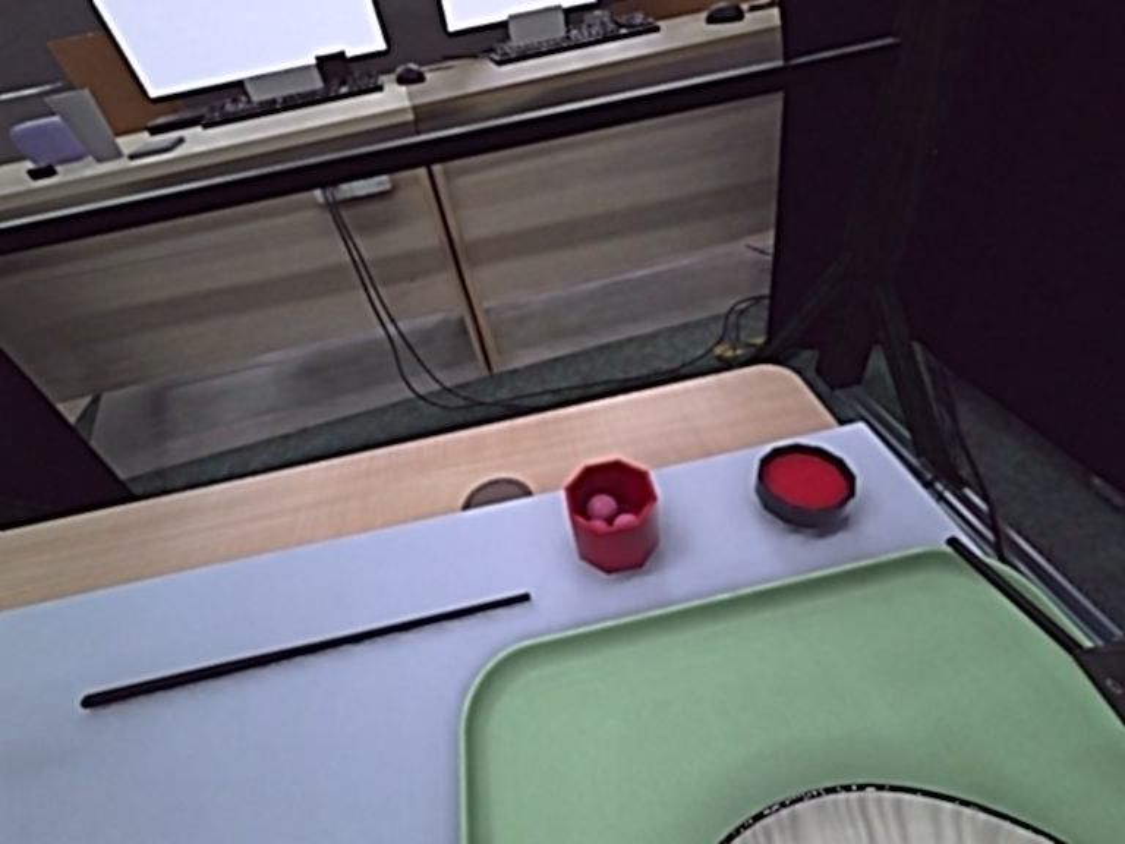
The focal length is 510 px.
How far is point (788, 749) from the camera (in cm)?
20.5
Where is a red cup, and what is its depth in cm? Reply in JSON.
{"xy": [611, 544], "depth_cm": 26.0}
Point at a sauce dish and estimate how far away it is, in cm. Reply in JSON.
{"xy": [809, 491], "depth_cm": 28.2}
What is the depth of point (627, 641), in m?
0.245
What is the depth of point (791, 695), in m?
0.219
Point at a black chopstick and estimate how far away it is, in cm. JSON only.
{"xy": [961, 551], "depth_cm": 18.4}
